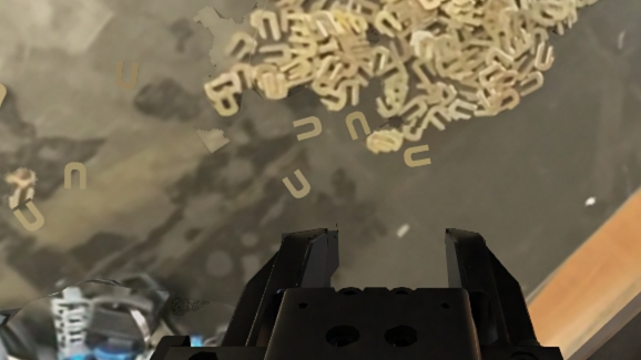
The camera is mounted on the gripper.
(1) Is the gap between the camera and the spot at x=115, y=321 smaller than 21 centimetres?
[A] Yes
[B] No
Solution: [B] No
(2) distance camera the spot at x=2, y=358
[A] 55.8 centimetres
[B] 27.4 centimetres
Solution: [B] 27.4 centimetres
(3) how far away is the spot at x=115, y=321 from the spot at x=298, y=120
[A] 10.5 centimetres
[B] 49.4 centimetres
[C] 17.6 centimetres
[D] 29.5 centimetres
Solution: [A] 10.5 centimetres
